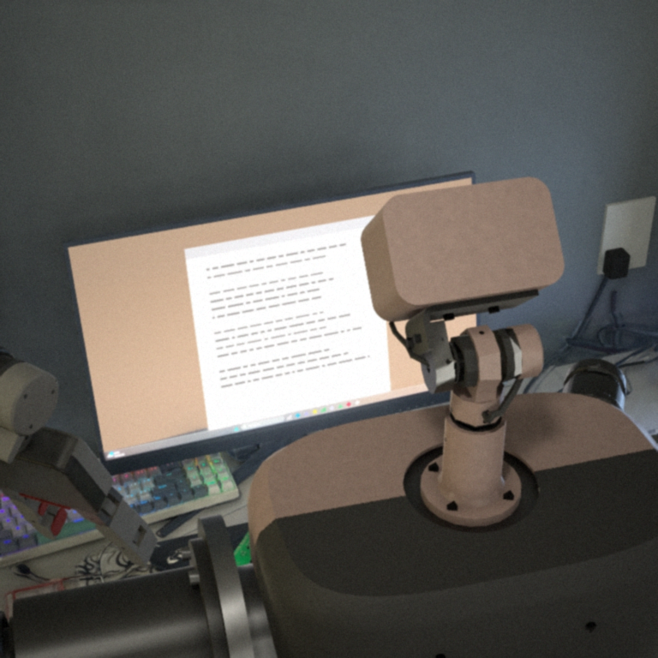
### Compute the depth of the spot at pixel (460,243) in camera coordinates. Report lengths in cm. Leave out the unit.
74.4

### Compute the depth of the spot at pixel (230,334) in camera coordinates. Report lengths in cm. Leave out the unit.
158.7

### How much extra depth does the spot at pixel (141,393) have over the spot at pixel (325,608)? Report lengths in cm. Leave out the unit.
82.4

